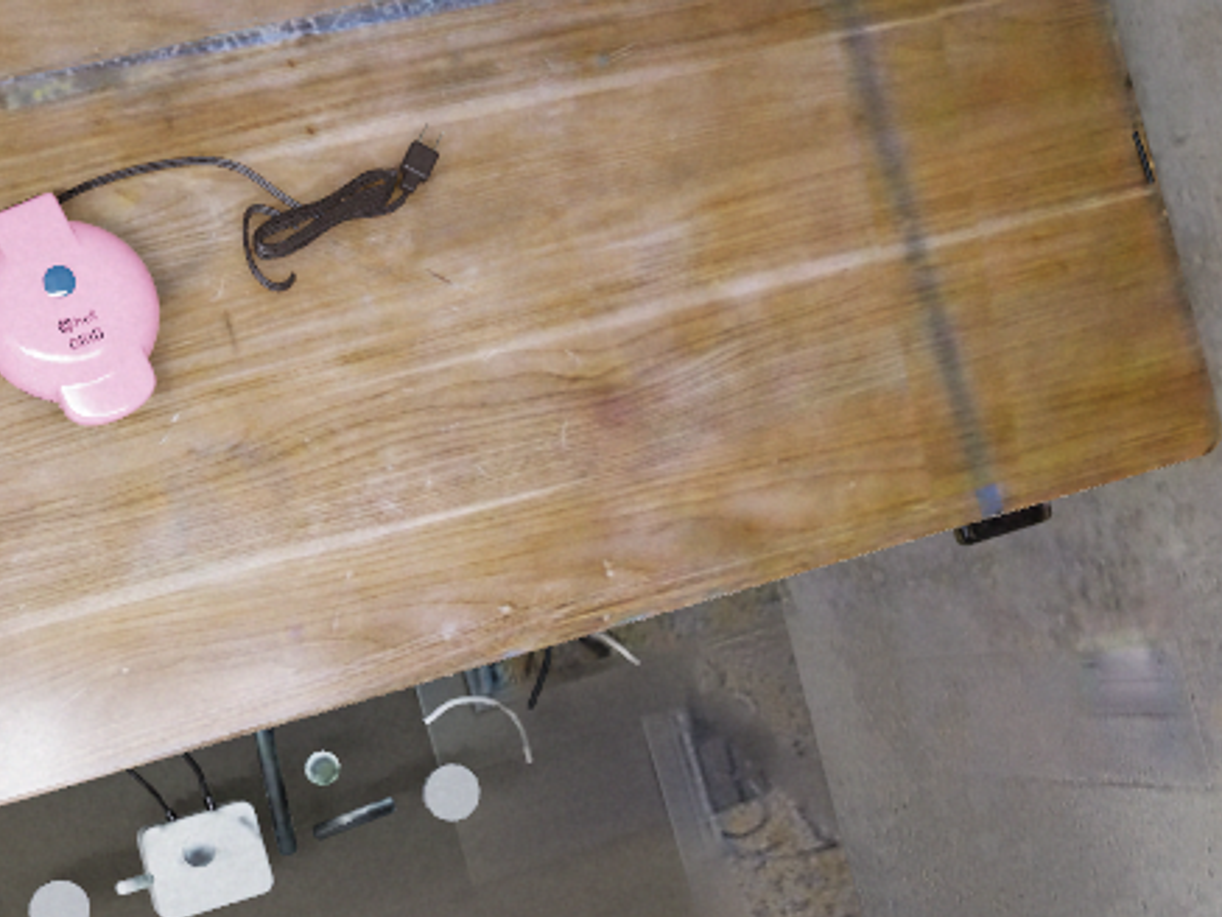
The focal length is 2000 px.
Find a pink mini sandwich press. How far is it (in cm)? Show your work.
Location: (74, 331)
Opposite edges: (16, 385), (114, 235)
Apparent size = sqrt((114 - 16)**2 + (385 - 235)**2) = 179 px
Real size ~ 12.0 cm
Depth = focal length * real size / apparent size = 2000 * 12.0 / 179 = 134.1 cm
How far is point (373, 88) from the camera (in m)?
1.454
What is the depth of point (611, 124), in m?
1.501
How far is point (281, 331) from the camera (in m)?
1.423
